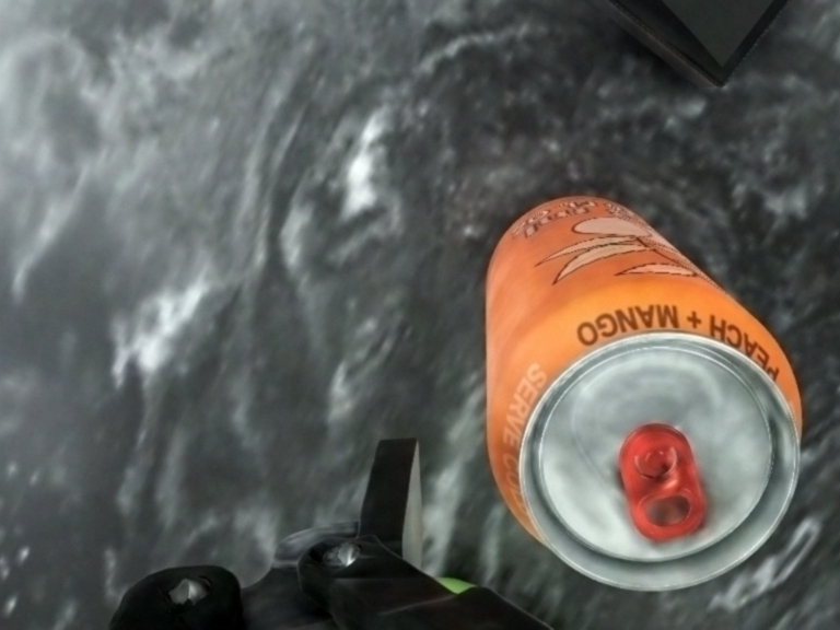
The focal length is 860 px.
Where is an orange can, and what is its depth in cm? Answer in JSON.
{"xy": [584, 343], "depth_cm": 16.5}
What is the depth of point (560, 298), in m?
0.180
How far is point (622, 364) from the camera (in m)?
0.164
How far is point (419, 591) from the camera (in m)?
0.101
